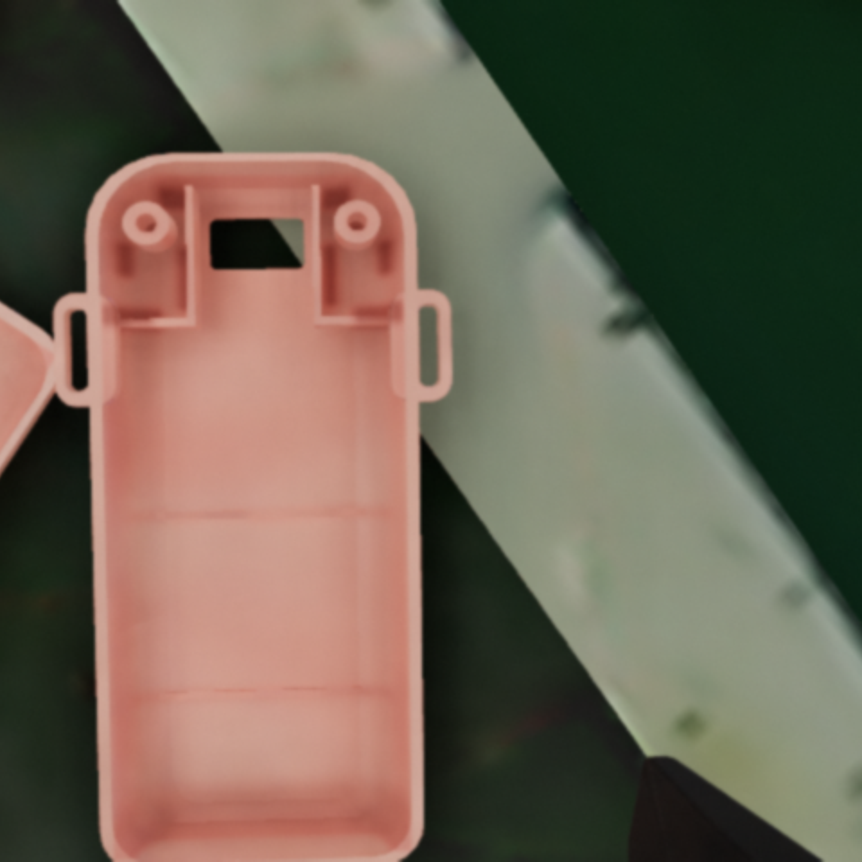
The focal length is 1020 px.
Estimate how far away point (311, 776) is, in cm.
14.2
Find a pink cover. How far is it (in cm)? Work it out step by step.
Pixel: (203, 417)
Edge pixels: (91, 507), (420, 507)
Apparent size = 420 - 91 = 329 px
Real size ≈ 4.2 cm
Distance = focal length · real size / apparent size = 1020 · 4.2 / 329 = 13.0 cm
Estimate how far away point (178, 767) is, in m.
0.14
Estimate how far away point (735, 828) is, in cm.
8.9
